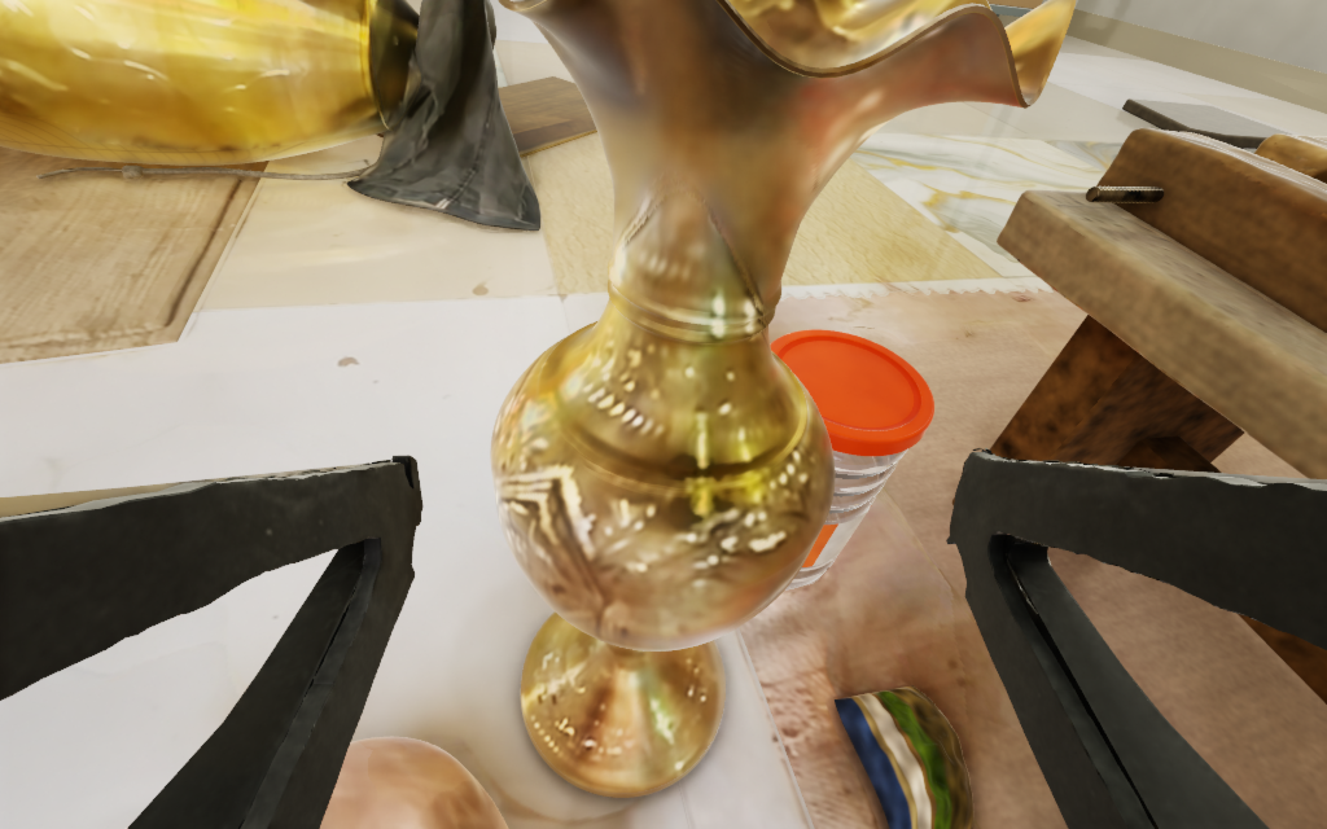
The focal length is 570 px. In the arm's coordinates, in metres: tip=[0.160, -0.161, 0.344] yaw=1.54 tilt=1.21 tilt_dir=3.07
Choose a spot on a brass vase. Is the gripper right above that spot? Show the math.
Brass vase: at (617, 485)
Spot straight below the gripper: below the picture
Gap right in the picture ≈ -0.010 m
Gap up in the picture ≈ 0.043 m
Picture right, in the arm's axes = (cos(yaw), sin(yaw)) = (cos(1.54), sin(1.54)) = (0.031, 1.000)
Picture up, in the arm's axes = (-sin(yaw), cos(yaw)) = (-1.000, 0.031)
Move = gap right × picture right + gap up × picture up = -0.010 × (0.031, 1.000) + 0.043 × (-1.000, 0.031) = (-0.043, -0.009) m
New position = tip + move = (0.160, -0.161) + (-0.043, -0.009) = (0.117, -0.170) m
Distance to move = √((-0.043)² + (-0.009)²) = 0.044 m
Lined up (within 0.02 m)? 0.044 ≥ 0.02, so no
